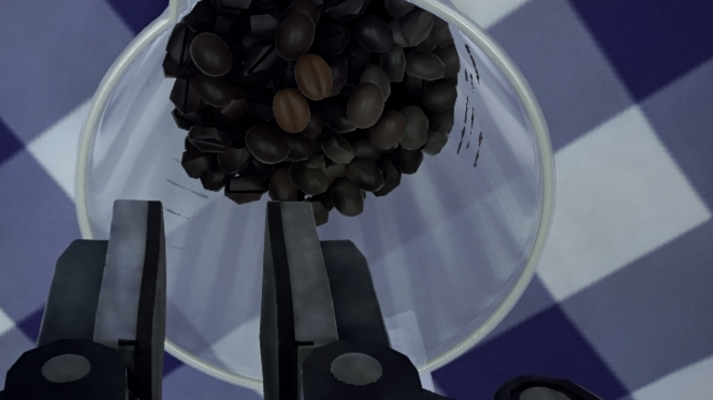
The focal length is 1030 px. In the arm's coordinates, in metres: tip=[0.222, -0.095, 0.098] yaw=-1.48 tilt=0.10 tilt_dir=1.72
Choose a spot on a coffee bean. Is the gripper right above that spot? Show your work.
Coffee bean: at (308, 79)
Where the gripper would land: (247, 62)
Error right in the picture ≈ 0.013 m
Error up in the picture ≈ 0.000 m
Picture right, in the arm's axes = (cos(yaw), sin(yaw)) = (cos(-1.48), sin(-1.48)) = (0.091, -0.996)
Picture up, in the arm's axes = (-sin(yaw), cos(yaw)) = (0.996, 0.091)
Move = error right × picture right + error up × picture up = 0.013 × (0.091, -0.996) + 0.000 × (0.996, 0.091) = (0.001, -0.013) m
New position = tip + move = (0.222, -0.095) + (0.001, -0.013) = (0.223, -0.108) m
Length of the move = √(0.001² + (-0.013)²) = 0.013 m
Lined up (within 0.02 m)? 0.013 < 0.02, so yes
